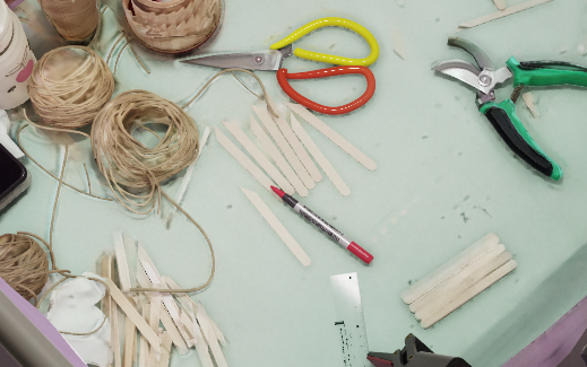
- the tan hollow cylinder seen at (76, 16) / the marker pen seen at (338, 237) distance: 0.3 metres.
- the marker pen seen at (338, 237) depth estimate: 2.3 metres.
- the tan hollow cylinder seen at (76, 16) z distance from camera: 2.3 metres.
